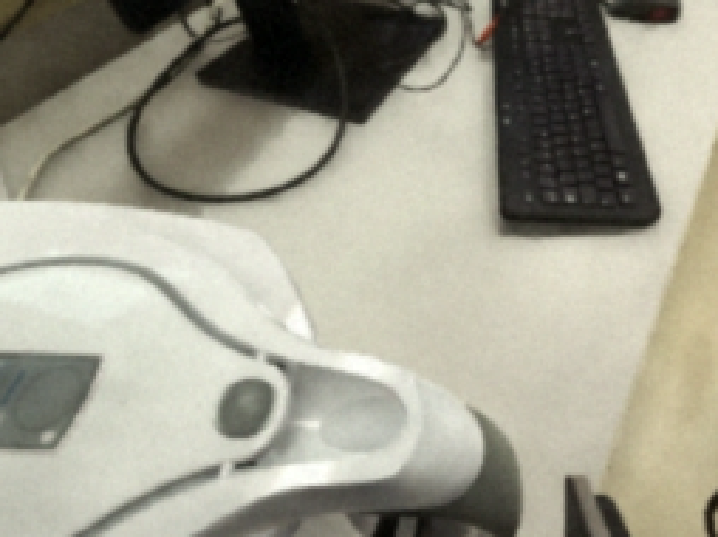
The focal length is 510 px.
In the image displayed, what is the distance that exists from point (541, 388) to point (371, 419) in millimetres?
278

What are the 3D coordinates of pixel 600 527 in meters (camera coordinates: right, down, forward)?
(0.063, 0.067, 0.124)

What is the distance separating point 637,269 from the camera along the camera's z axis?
0.409 metres

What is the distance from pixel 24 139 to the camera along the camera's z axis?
69.9 centimetres

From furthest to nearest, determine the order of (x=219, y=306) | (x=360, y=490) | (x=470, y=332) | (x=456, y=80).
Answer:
1. (x=456, y=80)
2. (x=470, y=332)
3. (x=219, y=306)
4. (x=360, y=490)

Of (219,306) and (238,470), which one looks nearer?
(238,470)

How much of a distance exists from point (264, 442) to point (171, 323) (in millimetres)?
43

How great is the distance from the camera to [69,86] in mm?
791

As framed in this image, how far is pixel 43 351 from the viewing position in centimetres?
14.8

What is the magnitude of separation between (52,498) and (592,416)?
12.87 inches

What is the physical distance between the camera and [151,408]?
5.33 inches

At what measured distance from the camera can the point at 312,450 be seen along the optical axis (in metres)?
0.134

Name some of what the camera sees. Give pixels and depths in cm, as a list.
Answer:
- computer mouse (628, 7): 63.0 cm
- black keyboard (552, 105): 52.3 cm

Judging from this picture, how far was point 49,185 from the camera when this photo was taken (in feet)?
2.090

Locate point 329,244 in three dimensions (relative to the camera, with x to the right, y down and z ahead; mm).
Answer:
(-19, -24, 505)

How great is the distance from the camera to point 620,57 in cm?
59.7

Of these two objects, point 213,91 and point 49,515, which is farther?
point 213,91

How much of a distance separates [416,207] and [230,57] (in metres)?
0.366
